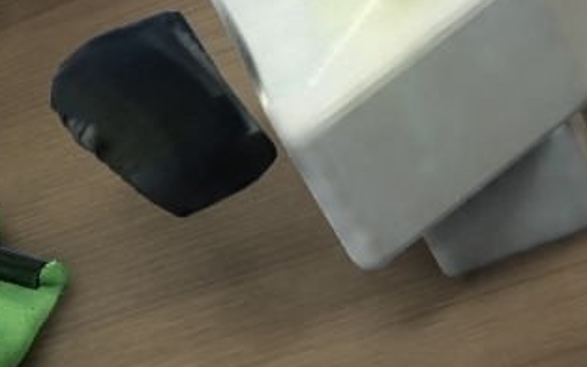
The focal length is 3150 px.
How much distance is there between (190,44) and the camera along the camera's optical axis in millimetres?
1118

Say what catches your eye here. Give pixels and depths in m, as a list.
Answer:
- white angular block (381, 42): 1.058 m

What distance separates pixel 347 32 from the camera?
1.07m

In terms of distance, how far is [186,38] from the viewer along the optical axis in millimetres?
1121

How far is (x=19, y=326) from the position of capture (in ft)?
3.96

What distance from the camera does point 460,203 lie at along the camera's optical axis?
3.606 ft

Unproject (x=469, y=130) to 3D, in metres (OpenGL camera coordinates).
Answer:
(0.060, 0.018, -1.083)

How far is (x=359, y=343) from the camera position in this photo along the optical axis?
1.15 meters

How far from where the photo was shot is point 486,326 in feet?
3.72

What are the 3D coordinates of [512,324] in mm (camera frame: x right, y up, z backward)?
(78, -51, -1131)

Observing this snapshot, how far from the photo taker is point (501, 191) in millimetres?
1124
